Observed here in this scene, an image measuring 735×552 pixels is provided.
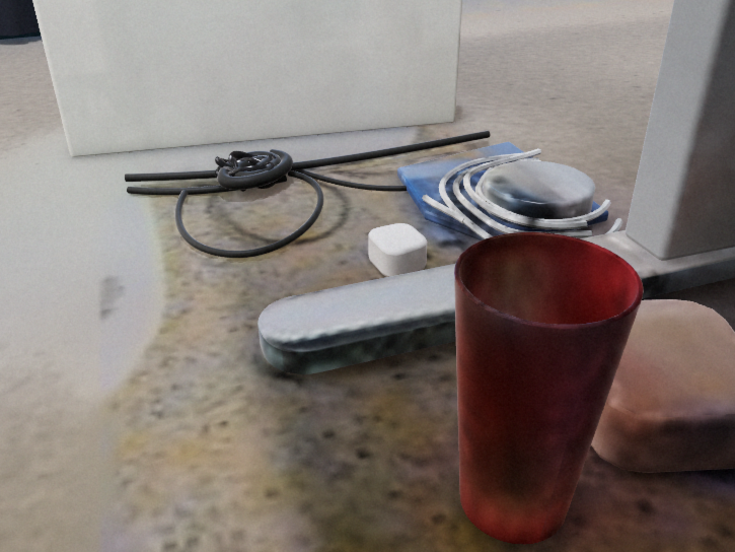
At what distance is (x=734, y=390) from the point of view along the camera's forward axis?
0.408 metres

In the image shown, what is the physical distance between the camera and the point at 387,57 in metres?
0.869

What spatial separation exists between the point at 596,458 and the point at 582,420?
11.9 cm

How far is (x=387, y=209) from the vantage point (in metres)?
0.714

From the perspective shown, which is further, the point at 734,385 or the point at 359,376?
the point at 359,376

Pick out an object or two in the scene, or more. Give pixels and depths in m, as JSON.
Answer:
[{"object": "red tumbler", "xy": [528, 315], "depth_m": 0.370}]

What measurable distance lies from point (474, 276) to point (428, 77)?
60.4cm

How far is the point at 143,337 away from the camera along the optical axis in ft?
1.730

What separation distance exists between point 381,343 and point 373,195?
29.2 cm

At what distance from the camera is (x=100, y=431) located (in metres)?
0.440

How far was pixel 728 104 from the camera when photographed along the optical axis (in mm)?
498

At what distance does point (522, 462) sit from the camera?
33.2cm

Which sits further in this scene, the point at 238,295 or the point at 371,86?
the point at 371,86

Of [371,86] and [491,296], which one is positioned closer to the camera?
[491,296]

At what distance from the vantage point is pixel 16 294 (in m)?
0.580

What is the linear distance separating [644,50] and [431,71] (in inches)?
21.81

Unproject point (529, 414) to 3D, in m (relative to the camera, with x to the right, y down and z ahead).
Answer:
(0.072, 0.062, 0.313)

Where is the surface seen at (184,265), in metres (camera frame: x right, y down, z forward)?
(-0.167, -0.010, 0.620)
